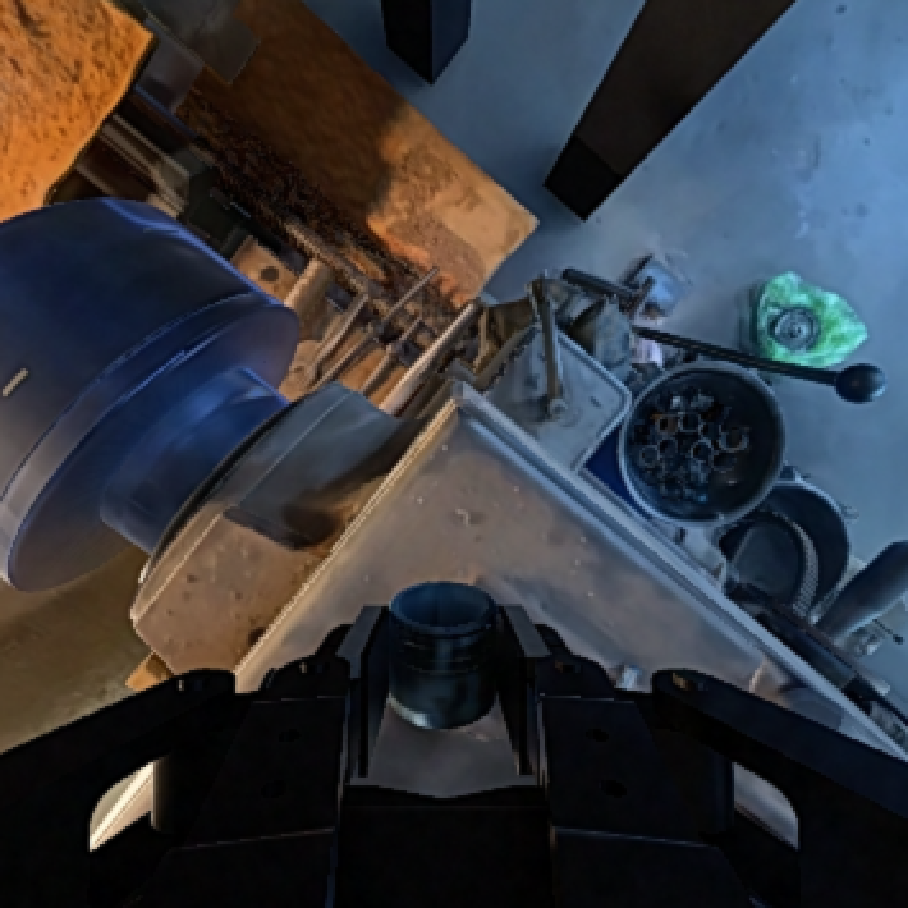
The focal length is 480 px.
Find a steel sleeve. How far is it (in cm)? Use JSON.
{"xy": [459, 694], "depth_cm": 11.2}
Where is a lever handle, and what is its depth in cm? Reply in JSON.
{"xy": [873, 384], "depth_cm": 49.0}
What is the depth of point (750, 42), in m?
0.567
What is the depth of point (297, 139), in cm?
73.9
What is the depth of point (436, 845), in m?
0.046
